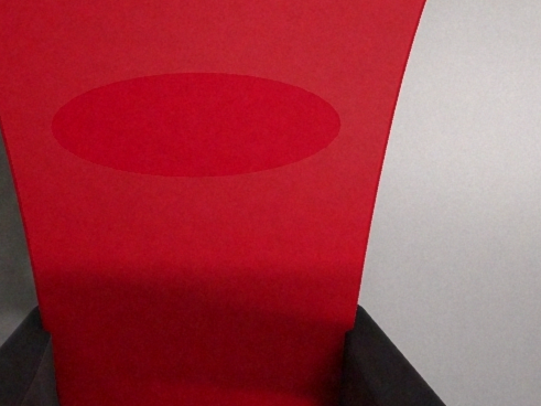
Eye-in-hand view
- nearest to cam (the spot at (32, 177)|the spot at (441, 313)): the spot at (32, 177)
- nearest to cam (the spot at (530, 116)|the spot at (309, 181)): the spot at (309, 181)
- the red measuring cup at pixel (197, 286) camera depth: 8.8 centimetres
